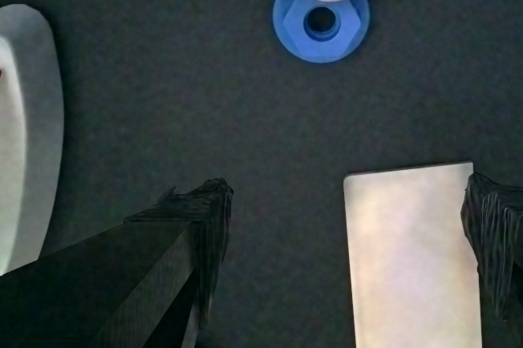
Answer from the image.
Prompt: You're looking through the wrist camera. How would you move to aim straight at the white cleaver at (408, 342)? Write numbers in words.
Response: thirty-four millimetres right and one hundred thirty-eight millimetres down

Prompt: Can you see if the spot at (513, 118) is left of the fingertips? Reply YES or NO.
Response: NO

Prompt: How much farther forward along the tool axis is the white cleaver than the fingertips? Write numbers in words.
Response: eighty-six millimetres

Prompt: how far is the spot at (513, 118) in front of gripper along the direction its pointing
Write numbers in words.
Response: one hundred four millimetres

